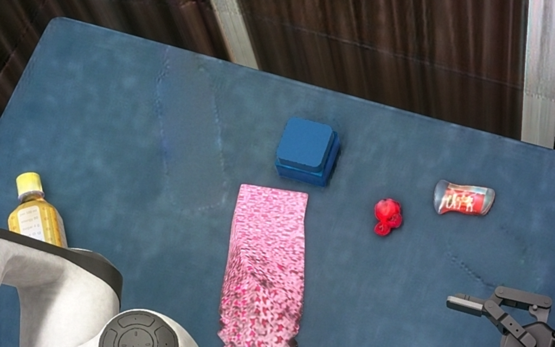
Query: What distance is the spot at pixel x=512, y=259 from the camera at in feet?
Result: 5.3 feet
Query: What is the distance between the camera and the spot at pixel x=157, y=64 in feet?
Result: 5.9 feet
Query: For this image, determine the depth of the spot at pixel x=175, y=80. (Unit: feet)
Result: 5.8 feet
Query: At what distance from the camera does the pink card seen at x=250, y=190 appear in feet?
Result: 5.5 feet
Query: Checking: how far is the red wrapped snack seen at x=453, y=194 from my camera right now in feet?
Result: 5.4 feet
